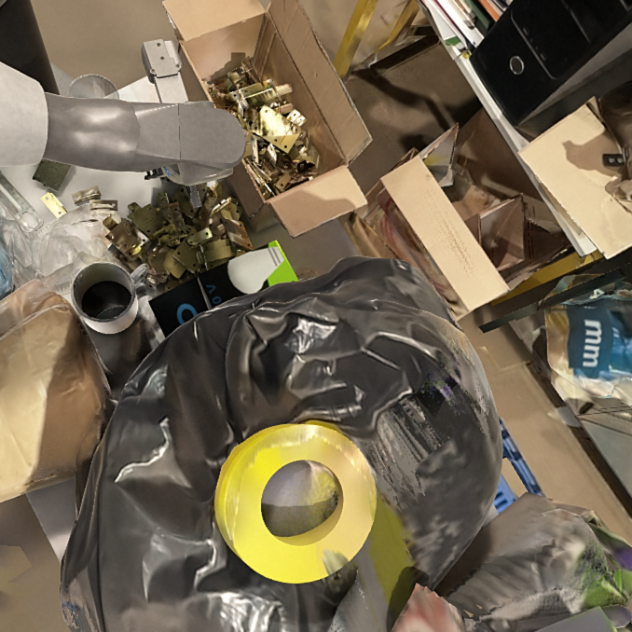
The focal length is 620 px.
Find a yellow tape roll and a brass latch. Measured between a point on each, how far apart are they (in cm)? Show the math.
Yellow tape roll: at (246, 516), depth: about 55.1 cm
Brass latch: at (146, 217), depth: about 88.4 cm
Difference across the image: about 37.7 cm
Depth difference = 88.4 - 55.1 = 33.3 cm
Total distance = sqrt(difference across the image^2 + depth difference^2) = sqrt(37.7^2 + 33.3^2) = 50.3 cm
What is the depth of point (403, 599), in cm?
71.2
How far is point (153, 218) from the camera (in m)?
0.884
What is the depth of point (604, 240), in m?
1.226
